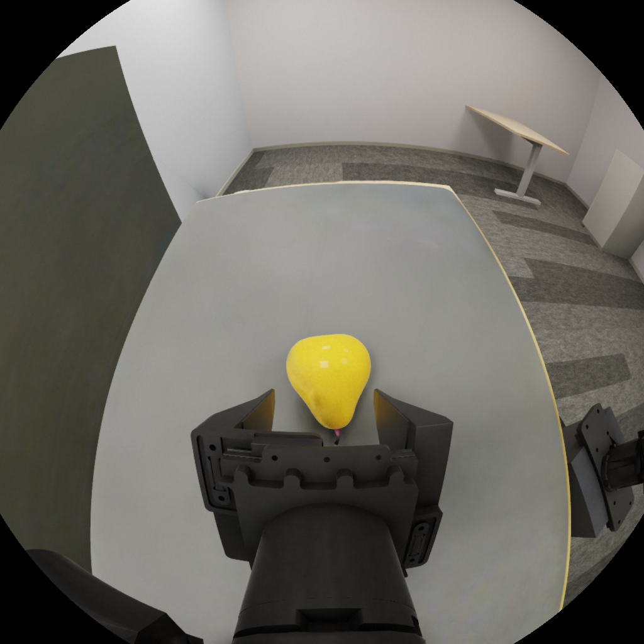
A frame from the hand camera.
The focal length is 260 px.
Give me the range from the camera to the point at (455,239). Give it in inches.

15.3 inches

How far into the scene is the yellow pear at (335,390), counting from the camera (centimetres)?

20.4 centimetres

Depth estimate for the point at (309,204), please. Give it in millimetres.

463 millimetres

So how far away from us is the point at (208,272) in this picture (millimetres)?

377 millimetres

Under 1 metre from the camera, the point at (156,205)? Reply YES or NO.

YES

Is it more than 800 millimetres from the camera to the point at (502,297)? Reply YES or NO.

NO

